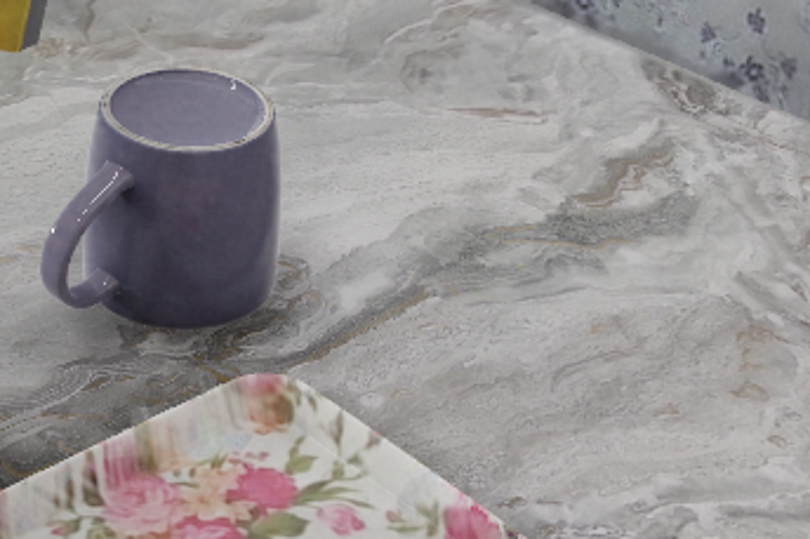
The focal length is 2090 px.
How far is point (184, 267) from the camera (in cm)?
87.9
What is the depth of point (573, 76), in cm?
112.0
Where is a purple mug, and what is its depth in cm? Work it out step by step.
Position in the image: (168, 264)
Endpoints: (143, 326), (208, 68)
Size in pixels = √((208 - 143)² + (326 - 68)²) = 266 px
True size ≈ 11.7 cm
Distance from the camera = focal length × true size / size in pixels = 2090 × 11.7 / 266 = 91.9 cm
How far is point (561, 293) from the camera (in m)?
0.950
